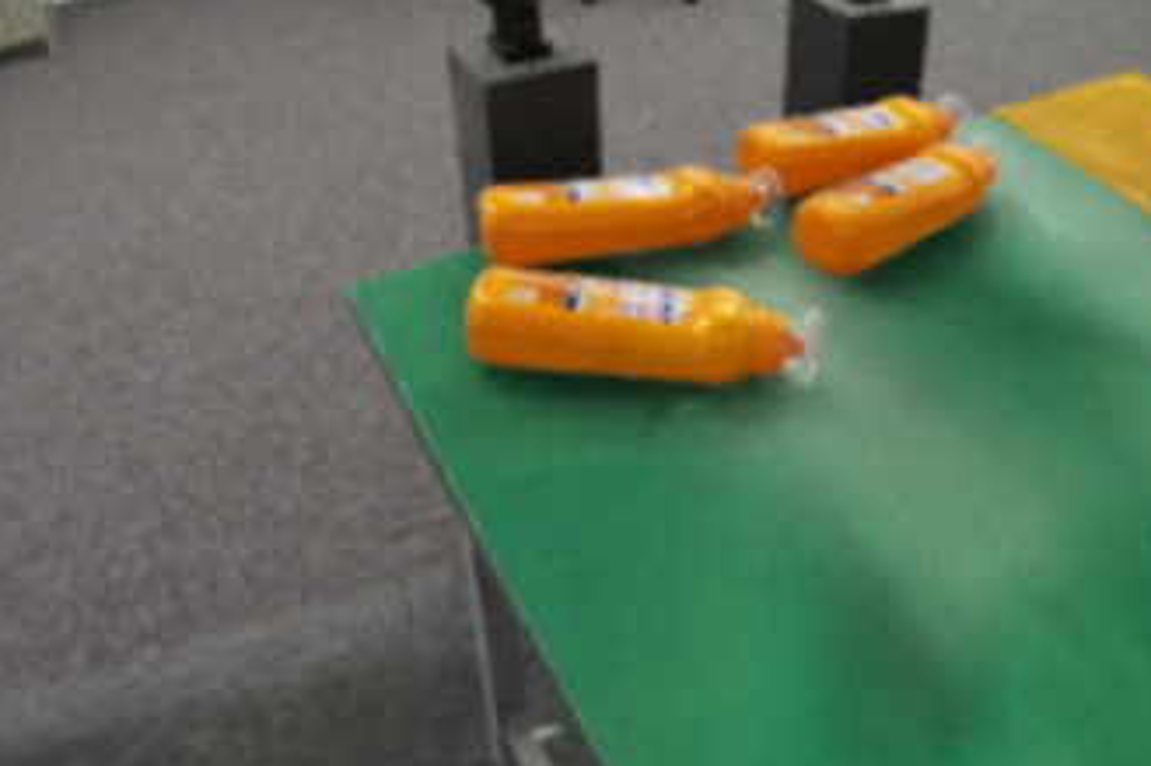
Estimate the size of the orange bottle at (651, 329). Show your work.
Actual size ≈ 26.6 cm
Endpoints: (465, 313), (783, 342)
Apparent size = √((783 - 465)² + (342 - 313)²) = 319 px
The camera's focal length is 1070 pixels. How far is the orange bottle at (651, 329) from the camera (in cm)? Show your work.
Distance = focal length · actual size / apparent size = 1070 · 26.6 / 319 = 89.2 cm
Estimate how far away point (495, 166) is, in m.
1.228
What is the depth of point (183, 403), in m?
2.123
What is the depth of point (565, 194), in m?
1.015
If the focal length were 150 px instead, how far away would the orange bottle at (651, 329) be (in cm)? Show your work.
Distance = focal length · actual size / apparent size = 150 · 26.6 / 319 = 12.5 cm
